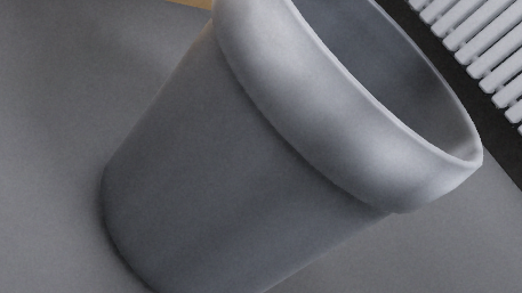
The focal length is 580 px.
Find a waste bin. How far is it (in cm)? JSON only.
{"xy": [307, 120], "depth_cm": 41.0}
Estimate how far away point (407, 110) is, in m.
0.630
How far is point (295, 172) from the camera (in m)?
0.441
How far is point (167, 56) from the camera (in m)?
0.842
